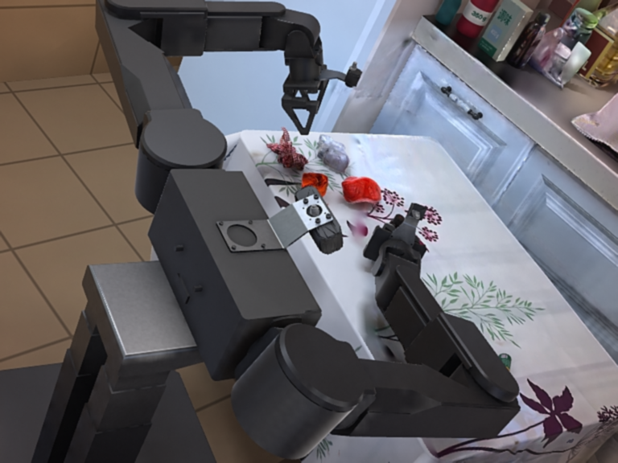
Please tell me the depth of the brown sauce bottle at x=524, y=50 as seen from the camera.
Around 2.03 m

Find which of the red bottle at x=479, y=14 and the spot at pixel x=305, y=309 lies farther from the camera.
The red bottle at x=479, y=14

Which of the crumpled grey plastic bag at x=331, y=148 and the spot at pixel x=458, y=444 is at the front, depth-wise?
The spot at pixel x=458, y=444

